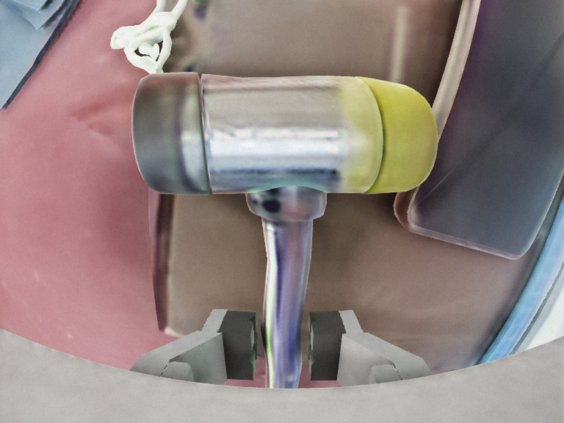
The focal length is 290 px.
Compare the depth of the surface at x=493, y=199 and the surface at x=161, y=283; which is closer to the camera? The surface at x=493, y=199.
How far from the camera would you say the surface at x=374, y=279 is? A rough figure will do. 4 inches.
How far is the surface at x=161, y=283 from the surface at x=451, y=192? A rough figure will do. 5 inches.
How much is the distance from the surface at x=374, y=279 to the surface at x=429, y=378? A rough figure will do. 3 inches.
Need depth of the surface at x=132, y=28 from the camera. A rough figure will do. 3 inches.
